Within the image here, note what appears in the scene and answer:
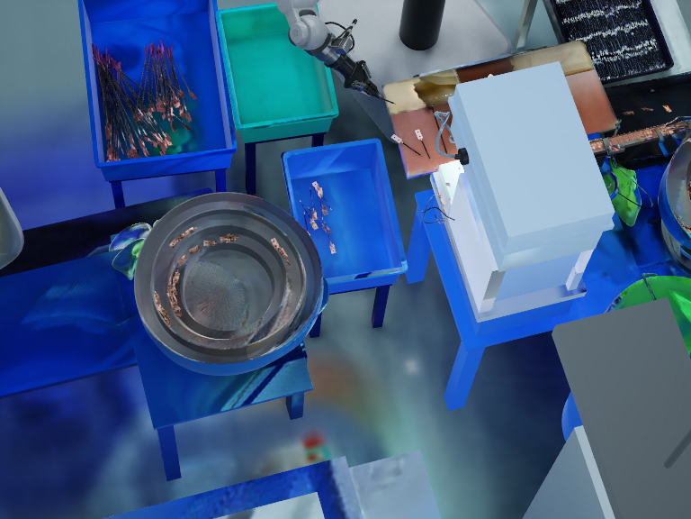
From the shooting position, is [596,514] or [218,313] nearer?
[596,514]

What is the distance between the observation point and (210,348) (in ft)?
14.258

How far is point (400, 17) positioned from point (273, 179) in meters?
0.672

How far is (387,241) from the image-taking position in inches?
198.31

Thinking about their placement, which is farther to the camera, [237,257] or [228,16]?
[228,16]

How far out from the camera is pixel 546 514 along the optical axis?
165.07 inches

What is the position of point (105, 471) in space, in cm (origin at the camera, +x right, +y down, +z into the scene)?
(-72.8, 64.3, 514.8)

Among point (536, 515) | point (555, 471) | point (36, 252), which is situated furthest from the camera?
point (36, 252)

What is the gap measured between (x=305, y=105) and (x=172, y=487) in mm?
1234

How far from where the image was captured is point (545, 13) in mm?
5854

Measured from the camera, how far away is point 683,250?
4533mm

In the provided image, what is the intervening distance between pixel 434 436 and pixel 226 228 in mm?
1113

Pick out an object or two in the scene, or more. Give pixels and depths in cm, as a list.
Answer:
- bowl feeder (257, 293): 450.4 cm
- blue bin (360, 161): 511.2 cm

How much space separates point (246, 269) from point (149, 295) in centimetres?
27.2

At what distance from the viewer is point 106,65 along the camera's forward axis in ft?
17.181

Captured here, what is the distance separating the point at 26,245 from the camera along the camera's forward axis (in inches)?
201.26

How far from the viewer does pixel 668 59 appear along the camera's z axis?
520.9 centimetres

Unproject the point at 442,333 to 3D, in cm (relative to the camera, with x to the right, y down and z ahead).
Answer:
(30.7, 23.5, 537.4)
